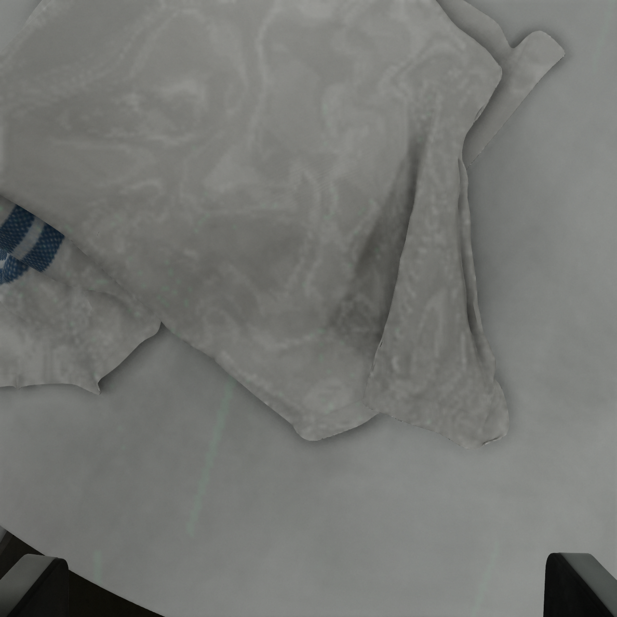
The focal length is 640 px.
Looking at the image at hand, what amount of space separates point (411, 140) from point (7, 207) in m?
0.15

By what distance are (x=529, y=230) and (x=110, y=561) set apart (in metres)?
0.28

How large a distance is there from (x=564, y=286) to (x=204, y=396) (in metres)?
0.18

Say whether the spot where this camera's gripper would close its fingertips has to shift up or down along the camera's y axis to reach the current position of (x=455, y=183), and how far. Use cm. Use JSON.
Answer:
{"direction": "up", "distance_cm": 9.6}

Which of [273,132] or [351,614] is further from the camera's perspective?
[351,614]

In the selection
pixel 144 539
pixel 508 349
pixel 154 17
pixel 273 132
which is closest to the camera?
pixel 154 17

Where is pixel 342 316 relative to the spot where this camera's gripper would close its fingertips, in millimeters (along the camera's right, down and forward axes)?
(15, -47, 148)

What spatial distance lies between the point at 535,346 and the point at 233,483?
0.525 ft

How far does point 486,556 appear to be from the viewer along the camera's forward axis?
28.5cm

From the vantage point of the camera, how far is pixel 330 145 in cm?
25.6

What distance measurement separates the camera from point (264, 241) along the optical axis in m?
0.26

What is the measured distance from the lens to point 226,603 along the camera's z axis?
0.33m

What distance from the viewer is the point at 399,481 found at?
294mm

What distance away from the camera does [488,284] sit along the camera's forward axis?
0.27 metres

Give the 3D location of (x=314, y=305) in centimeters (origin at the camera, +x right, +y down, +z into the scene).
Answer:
(0.2, -0.1, 27.4)

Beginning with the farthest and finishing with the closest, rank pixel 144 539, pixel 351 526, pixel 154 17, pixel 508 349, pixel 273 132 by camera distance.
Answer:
pixel 144 539 > pixel 351 526 > pixel 508 349 > pixel 273 132 > pixel 154 17

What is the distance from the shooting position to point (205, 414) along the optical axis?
0.32 m

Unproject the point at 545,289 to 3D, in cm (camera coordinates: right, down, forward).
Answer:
(9.9, -0.8, 26.7)

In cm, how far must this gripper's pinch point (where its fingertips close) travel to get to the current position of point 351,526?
18.5

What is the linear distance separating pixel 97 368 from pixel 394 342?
0.17 meters

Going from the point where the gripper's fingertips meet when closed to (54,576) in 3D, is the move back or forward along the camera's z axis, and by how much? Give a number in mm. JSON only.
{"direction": "back", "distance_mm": 21}

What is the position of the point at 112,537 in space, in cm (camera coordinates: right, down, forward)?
(-10.6, 12.4, 34.7)

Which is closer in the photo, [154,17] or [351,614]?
[154,17]

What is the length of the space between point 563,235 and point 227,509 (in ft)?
0.67

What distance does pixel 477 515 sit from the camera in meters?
0.28

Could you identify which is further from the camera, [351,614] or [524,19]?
[351,614]

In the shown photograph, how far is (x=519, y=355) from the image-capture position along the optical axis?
273mm
